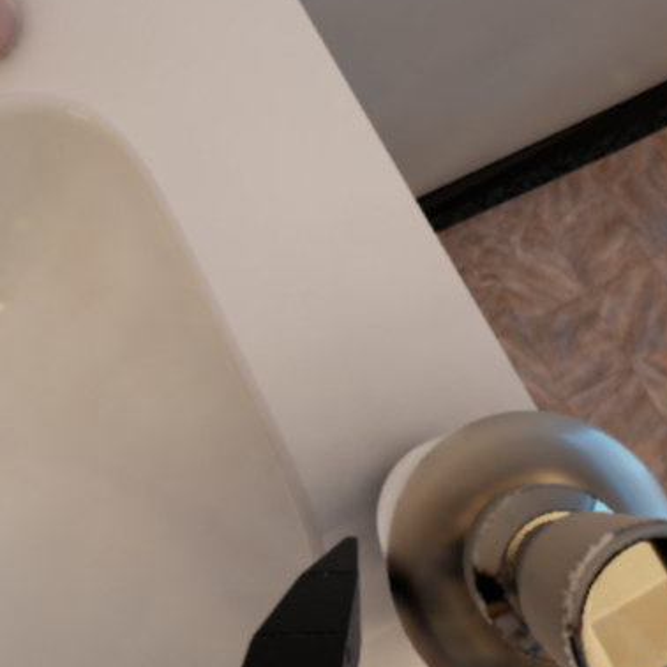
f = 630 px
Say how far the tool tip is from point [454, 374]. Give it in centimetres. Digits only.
12.2
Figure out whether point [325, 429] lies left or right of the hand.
left
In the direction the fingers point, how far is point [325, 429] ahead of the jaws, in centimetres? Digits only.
11.4
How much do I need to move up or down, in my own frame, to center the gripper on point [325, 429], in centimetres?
0.2 up
